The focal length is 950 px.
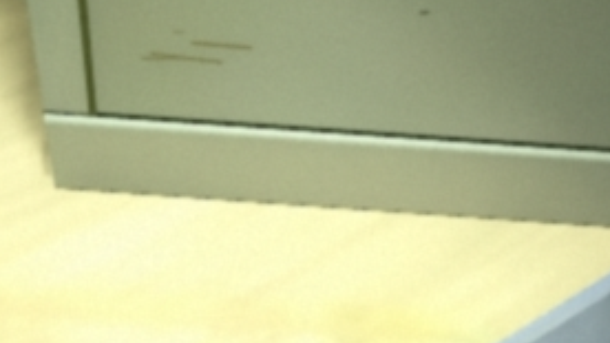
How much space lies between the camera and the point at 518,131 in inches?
11.50

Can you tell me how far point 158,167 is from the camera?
304mm

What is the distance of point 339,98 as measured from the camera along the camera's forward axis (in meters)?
0.279

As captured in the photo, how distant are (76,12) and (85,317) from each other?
96 millimetres

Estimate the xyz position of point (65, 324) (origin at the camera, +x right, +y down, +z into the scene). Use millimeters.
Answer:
(-73, 47, 285)

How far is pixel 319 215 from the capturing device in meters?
0.320

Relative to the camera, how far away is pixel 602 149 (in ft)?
0.981

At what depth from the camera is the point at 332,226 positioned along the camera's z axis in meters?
0.318

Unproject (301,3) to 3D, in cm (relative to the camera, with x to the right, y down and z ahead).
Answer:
(-0.1, -4.3, 24.8)

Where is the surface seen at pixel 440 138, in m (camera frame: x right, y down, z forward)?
(0.040, -0.010, 0.294)

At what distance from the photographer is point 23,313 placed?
285mm

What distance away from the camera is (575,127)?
291 mm

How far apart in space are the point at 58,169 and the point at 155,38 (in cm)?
7.1

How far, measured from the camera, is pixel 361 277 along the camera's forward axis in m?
0.308
